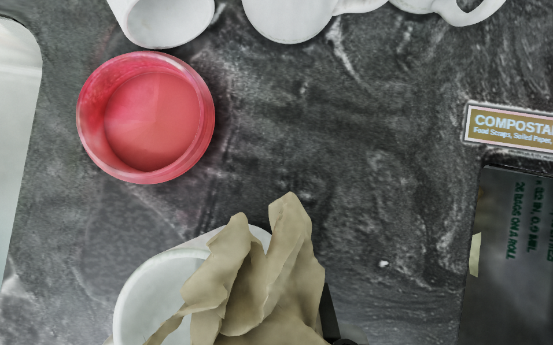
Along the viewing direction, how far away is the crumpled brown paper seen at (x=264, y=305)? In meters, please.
approx. 0.08 meters

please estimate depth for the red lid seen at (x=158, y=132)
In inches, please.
approx. 9 inches

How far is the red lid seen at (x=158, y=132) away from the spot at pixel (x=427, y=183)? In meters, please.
approx. 0.22 meters

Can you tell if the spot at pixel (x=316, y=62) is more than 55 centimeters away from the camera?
no

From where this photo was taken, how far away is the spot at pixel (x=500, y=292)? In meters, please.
approx. 0.39 meters

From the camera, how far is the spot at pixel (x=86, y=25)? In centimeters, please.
approx. 23 centimeters

